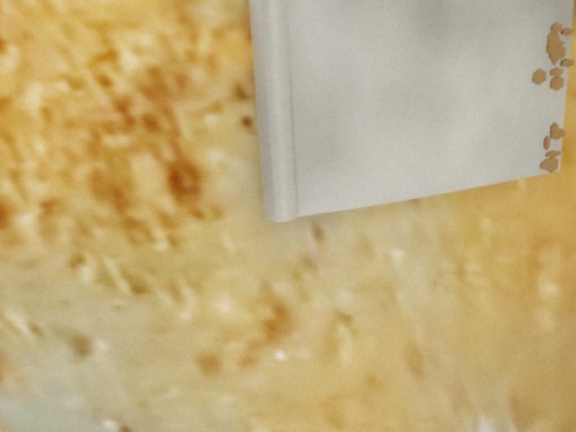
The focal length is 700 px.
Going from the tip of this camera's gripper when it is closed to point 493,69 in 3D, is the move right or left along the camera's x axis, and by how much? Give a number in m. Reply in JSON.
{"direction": "right", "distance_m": 0.057}

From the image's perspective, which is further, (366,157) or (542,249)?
(542,249)

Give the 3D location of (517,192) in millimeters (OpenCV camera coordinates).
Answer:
(67, -7, 203)

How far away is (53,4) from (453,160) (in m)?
0.107

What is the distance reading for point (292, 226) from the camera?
18.8 centimetres

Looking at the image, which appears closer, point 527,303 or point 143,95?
point 143,95

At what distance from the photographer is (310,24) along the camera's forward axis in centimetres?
16.4

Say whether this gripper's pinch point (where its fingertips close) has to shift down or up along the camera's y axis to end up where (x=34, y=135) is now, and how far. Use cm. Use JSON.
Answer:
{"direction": "up", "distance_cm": 2.4}

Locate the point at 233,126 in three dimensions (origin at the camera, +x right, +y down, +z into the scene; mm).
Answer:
(-14, -22, 175)

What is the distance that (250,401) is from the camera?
0.203 metres

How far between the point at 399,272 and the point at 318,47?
0.071m

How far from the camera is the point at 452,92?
0.597 feet

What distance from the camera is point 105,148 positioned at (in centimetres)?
16.8

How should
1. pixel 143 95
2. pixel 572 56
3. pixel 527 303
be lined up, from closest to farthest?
pixel 143 95 → pixel 572 56 → pixel 527 303

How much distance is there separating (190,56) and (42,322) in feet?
0.253

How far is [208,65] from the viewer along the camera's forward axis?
16.8cm

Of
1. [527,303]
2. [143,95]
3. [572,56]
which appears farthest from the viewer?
[527,303]

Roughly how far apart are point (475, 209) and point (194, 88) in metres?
0.088

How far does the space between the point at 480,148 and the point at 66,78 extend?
4.25 inches

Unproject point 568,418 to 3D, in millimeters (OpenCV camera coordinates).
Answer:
(97, 70, 239)

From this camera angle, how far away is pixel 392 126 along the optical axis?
0.179 meters

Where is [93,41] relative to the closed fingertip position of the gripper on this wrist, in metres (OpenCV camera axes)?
(-0.041, -0.045, 0.075)

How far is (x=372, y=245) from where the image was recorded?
196 mm

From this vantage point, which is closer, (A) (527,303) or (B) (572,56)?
(B) (572,56)

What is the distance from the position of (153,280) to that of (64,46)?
0.062 metres

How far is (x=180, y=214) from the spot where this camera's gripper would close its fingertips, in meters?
0.098

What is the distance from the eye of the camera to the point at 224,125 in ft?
0.571
